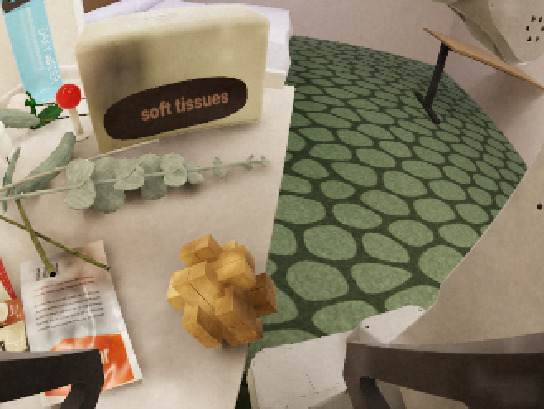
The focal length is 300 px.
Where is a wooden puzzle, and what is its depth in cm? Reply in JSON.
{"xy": [222, 292], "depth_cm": 14.2}
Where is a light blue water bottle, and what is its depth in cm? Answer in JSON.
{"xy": [37, 63], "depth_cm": 36.4}
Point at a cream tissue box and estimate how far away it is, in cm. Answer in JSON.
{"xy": [205, 67], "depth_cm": 27.6}
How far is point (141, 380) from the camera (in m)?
0.148
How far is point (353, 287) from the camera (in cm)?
114.3
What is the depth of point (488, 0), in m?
0.159
